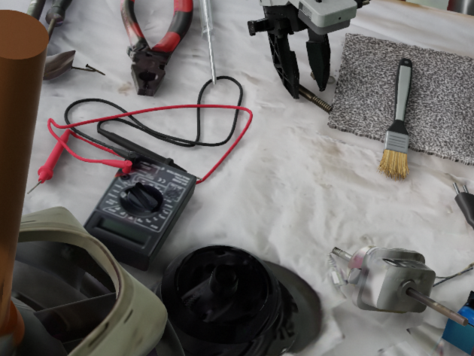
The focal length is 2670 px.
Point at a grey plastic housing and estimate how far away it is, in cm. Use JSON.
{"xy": [108, 347], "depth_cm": 240.3}
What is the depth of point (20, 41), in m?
2.134
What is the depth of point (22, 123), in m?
2.173
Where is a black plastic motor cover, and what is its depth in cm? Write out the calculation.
Location: (223, 298)
Edge pixels: (160, 293), (281, 293)
Size in the image = 281 - 160 = 121 px
Real size ≈ 11.6 cm
Distance = focal length · real size / size in the image = 2670 · 11.6 / 121 = 256.0 cm
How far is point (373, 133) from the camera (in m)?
2.801
